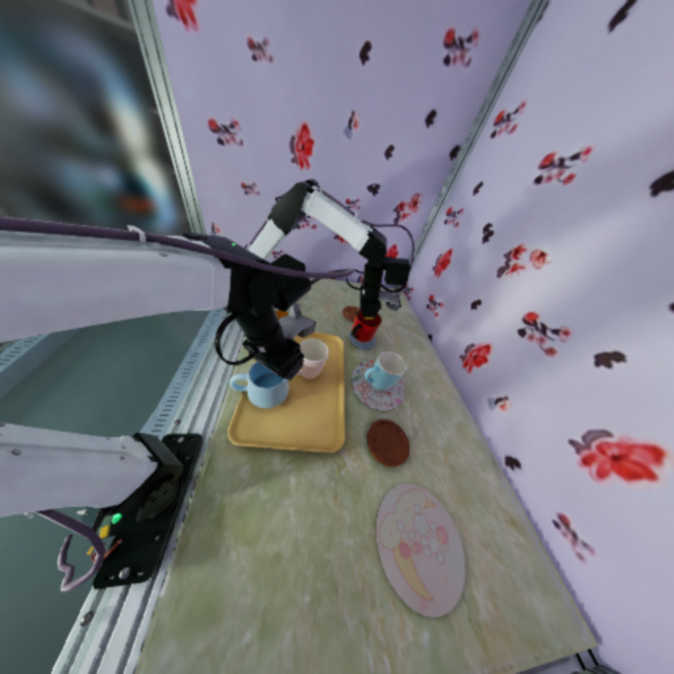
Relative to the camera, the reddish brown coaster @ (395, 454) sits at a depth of 48.6 centimetres.
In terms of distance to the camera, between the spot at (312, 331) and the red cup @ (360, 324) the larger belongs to the red cup @ (360, 324).
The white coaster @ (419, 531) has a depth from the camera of 40.1 centimetres.
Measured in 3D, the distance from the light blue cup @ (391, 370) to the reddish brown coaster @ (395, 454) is 22.9 centimetres.
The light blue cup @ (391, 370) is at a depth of 62.2 centimetres.
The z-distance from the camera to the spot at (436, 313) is 84.8 centimetres.
